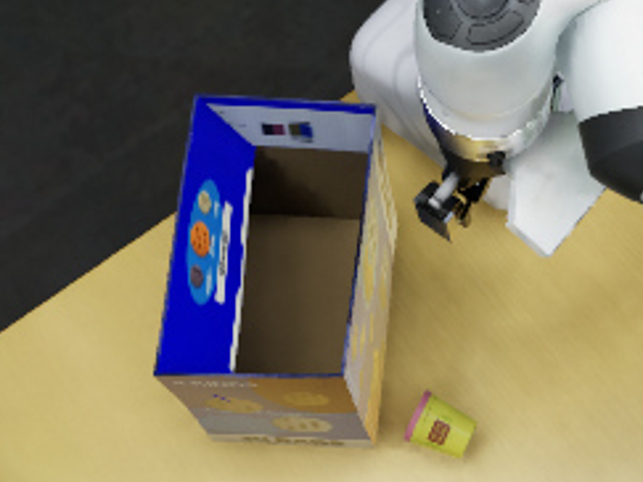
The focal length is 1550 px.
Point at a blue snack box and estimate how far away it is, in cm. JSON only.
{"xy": [310, 223], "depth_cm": 152.5}
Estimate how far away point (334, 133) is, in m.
1.350
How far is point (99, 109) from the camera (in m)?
2.454
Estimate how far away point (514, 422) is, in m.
1.436
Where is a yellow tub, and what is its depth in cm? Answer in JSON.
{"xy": [451, 433], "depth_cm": 139.6}
